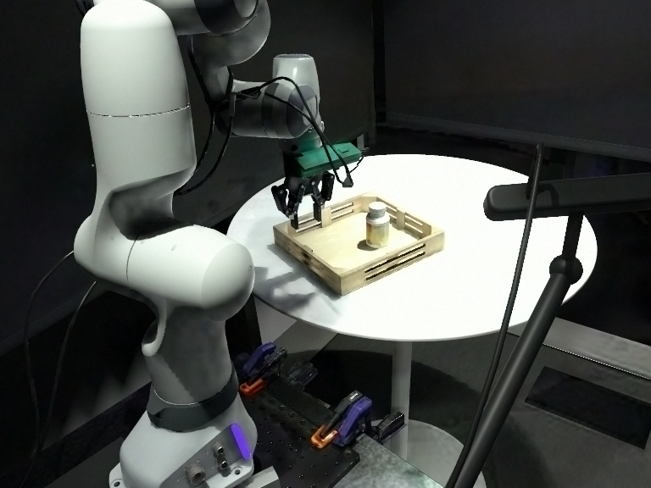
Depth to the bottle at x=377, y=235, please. 137.3 cm.
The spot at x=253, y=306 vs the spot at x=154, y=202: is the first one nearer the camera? No.
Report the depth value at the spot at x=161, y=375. 76.4 cm.
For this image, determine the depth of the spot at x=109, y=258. 69.6 cm.
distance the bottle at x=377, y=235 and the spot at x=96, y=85 86.6 cm.
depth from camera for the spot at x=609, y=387 235.4 cm.
